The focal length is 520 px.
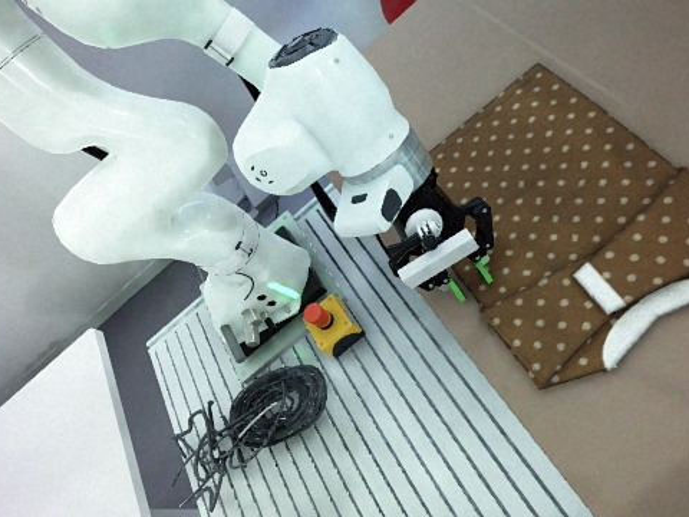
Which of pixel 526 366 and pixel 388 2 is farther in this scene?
pixel 388 2

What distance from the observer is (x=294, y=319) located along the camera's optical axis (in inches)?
36.80

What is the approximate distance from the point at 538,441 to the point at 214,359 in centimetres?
63.9

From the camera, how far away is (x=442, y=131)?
2.613 feet

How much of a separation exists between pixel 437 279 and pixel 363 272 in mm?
308

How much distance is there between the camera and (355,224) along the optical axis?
51.5cm

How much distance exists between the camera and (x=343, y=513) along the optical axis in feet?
2.529

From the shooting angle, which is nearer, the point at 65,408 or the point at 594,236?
the point at 594,236

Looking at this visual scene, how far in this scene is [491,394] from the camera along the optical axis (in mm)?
742

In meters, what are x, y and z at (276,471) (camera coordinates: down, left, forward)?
(0.348, 0.111, 0.849)

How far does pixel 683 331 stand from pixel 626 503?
187 millimetres

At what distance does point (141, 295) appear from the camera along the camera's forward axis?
229.9 centimetres

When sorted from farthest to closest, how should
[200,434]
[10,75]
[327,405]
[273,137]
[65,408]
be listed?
[65,408]
[200,434]
[327,405]
[10,75]
[273,137]

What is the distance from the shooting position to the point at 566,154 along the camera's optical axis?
2.237 feet

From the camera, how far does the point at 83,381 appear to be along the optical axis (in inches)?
43.08

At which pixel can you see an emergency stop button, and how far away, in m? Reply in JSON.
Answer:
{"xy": [327, 326], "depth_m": 0.840}

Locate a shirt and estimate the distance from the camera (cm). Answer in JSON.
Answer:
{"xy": [681, 244], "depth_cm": 57.0}

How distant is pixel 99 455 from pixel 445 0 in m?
1.049

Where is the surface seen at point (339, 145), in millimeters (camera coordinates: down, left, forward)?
(-109, 5, 500)
